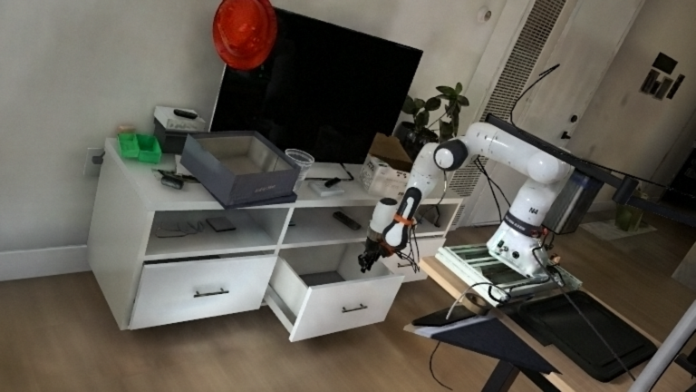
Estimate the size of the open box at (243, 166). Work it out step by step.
Physical size ≈ 38.3 cm
Edges: (187, 169), (298, 164)
Apparent size = sqrt((298 - 187)^2 + (169 - 164)^2) = 111 px
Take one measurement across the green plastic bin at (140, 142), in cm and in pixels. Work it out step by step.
Physical size ≈ 14.1 cm
Edges: (119, 145), (161, 150)
Apparent size = sqrt((161 - 119)^2 + (150 - 145)^2) = 42 px
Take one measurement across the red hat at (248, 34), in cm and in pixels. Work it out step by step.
Physical size ≈ 22.3 cm
Edges: (213, 34), (276, 34)
Apparent size = 276 - 213 = 63 px
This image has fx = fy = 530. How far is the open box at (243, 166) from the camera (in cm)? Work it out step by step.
Depth = focal length * physical size / apparent size = 530 * 38.3 / 111 = 182.9 cm
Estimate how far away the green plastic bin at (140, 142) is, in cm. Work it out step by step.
Depth = focal length * physical size / apparent size = 530 * 14.1 / 42 = 177.9 cm
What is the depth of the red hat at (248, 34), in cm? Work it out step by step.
Depth = focal length * physical size / apparent size = 530 * 22.3 / 63 = 187.6 cm
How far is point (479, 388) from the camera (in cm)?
233.2
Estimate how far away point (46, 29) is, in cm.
160.0
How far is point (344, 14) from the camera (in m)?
2.28
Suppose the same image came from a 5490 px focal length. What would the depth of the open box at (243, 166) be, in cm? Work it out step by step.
Depth = focal length * physical size / apparent size = 5490 * 38.3 / 111 = 1894.3 cm
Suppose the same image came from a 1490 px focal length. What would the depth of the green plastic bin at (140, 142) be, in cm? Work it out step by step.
Depth = focal length * physical size / apparent size = 1490 * 14.1 / 42 = 500.2 cm
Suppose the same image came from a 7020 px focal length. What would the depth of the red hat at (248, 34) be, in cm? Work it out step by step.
Depth = focal length * physical size / apparent size = 7020 * 22.3 / 63 = 2484.9 cm
